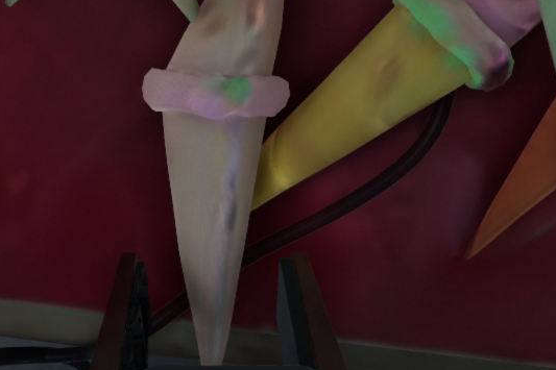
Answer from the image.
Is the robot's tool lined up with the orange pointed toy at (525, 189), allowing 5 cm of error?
No.
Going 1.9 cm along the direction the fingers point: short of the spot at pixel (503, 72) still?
No.
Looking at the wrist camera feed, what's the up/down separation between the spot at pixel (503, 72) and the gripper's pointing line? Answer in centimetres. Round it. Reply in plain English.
Jog 6 cm up.
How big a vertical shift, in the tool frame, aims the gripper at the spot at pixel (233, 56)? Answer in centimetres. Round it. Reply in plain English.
Estimate: 6 cm up.
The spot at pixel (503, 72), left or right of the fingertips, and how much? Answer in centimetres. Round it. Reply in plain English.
Best guess: 7 cm right.
